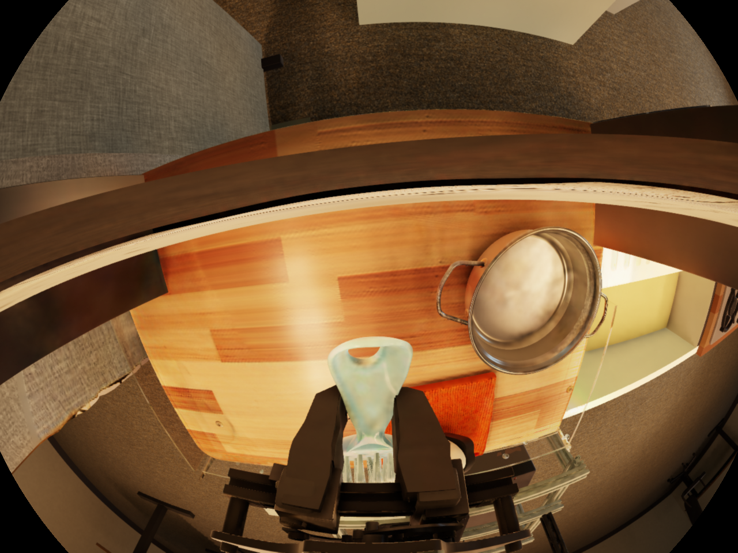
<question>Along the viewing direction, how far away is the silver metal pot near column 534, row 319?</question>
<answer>approx. 0.175 m</answer>
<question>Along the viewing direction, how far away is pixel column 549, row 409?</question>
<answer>approx. 0.208 m</answer>
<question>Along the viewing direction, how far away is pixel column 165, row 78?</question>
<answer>approx. 0.237 m</answer>
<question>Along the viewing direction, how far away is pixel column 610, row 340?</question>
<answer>approx. 0.298 m</answer>
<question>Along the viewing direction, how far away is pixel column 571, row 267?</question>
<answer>approx. 0.159 m</answer>
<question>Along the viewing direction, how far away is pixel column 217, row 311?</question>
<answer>approx. 0.179 m</answer>
